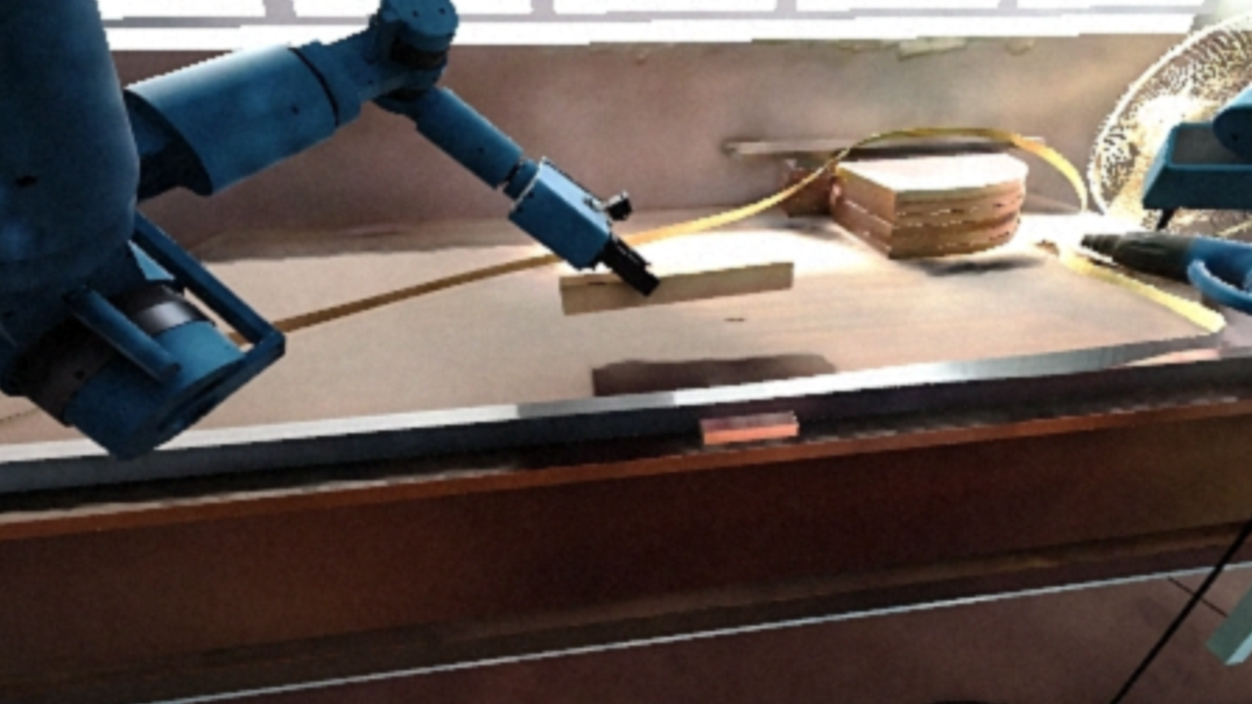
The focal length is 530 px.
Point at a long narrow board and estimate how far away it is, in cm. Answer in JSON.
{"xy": [828, 152], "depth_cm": 105.4}
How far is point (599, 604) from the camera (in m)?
0.56
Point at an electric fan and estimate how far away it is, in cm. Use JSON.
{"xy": [1124, 160], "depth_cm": 106.4}
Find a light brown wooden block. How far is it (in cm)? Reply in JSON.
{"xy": [764, 277], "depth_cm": 58.9}
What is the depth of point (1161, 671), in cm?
107.4
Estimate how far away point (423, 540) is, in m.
0.49
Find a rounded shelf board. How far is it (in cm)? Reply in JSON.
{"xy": [912, 171], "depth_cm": 94.8}
